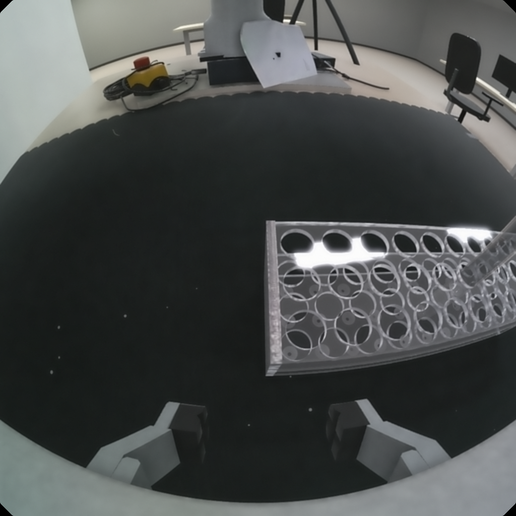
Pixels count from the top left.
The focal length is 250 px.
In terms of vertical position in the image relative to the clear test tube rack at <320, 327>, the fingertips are further down.
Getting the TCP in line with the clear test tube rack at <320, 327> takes 34 mm right and 15 mm up.
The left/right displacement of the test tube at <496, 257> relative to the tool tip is 130 mm right.
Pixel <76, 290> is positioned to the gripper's left.
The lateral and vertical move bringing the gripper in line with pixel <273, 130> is 20 mm right and 238 mm up.
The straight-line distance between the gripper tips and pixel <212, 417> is 90 mm.
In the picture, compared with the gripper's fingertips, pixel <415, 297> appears higher.
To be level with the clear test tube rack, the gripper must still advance 64 mm.
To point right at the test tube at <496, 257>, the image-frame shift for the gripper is up.
